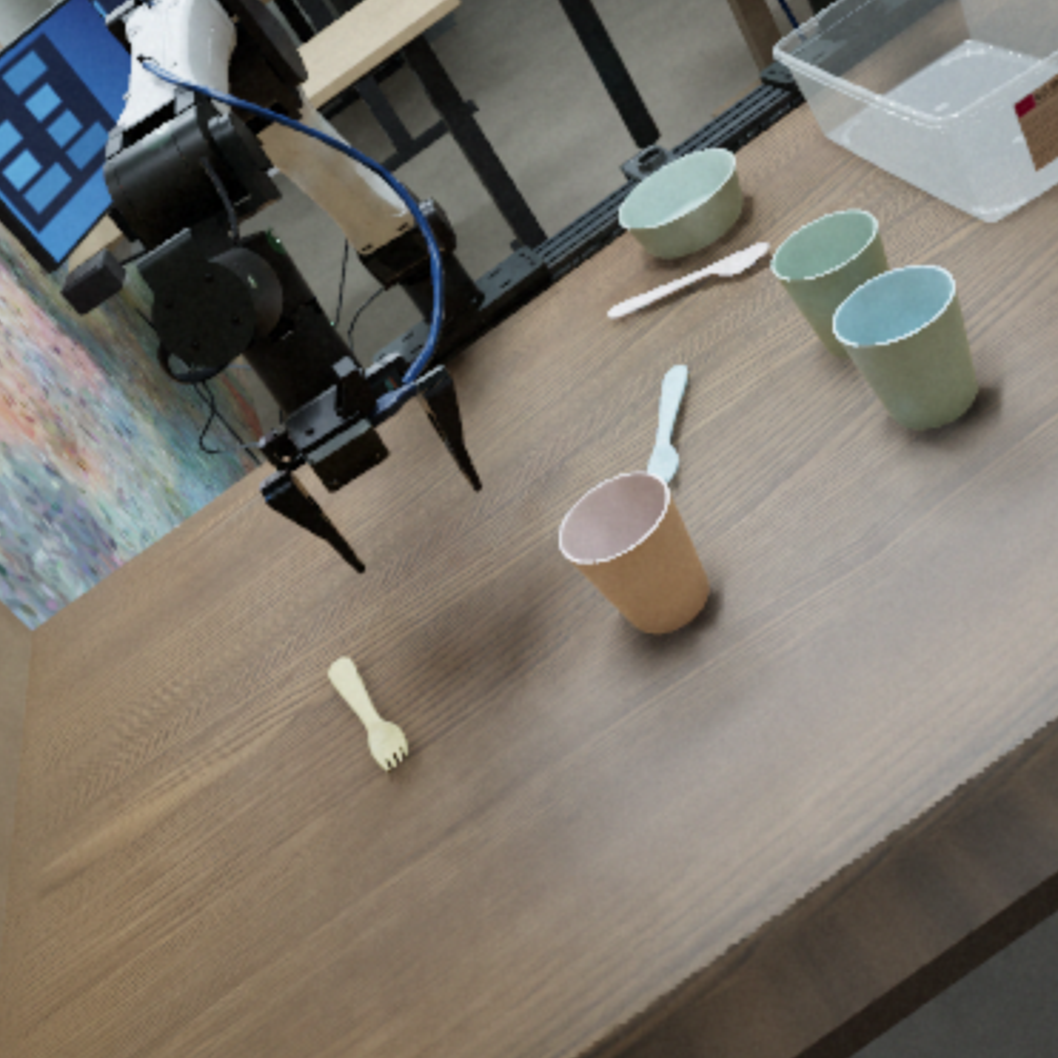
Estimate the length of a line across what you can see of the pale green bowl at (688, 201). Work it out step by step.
True span ~ 10.7 cm
Endpoints: (630, 233), (738, 179)
Span in pixels = sqrt((738 - 630)**2 + (233 - 179)**2) = 121 px
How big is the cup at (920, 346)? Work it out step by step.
True span ~ 10.1 cm
Endpoints: (875, 278), (963, 410)
Span in pixels = sqrt((963 - 875)**2 + (410 - 278)**2) = 159 px
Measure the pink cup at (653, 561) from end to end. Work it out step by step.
True span ~ 10.2 cm
Endpoints: (590, 490), (698, 611)
Span in pixels = sqrt((698 - 590)**2 + (611 - 490)**2) = 162 px
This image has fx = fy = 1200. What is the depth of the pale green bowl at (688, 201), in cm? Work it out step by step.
Distance from the camera = focal length * true span / span in pixels = 1200 * 10.7 / 121 = 106.1 cm
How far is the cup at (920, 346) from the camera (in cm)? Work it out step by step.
Distance from the camera = focal length * true span / span in pixels = 1200 * 10.1 / 159 = 76.2 cm
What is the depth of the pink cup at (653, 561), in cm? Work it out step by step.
Distance from the camera = focal length * true span / span in pixels = 1200 * 10.2 / 162 = 75.6 cm
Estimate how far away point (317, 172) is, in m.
1.00
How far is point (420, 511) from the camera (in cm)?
102.7
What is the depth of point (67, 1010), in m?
0.80
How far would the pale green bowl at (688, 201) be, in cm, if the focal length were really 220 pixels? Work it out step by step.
Distance from the camera = focal length * true span / span in pixels = 220 * 10.7 / 121 = 19.5 cm
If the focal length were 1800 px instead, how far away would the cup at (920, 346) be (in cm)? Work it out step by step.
Distance from the camera = focal length * true span / span in pixels = 1800 * 10.1 / 159 = 114.3 cm
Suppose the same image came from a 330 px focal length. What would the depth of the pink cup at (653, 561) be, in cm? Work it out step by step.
Distance from the camera = focal length * true span / span in pixels = 330 * 10.2 / 162 = 20.8 cm
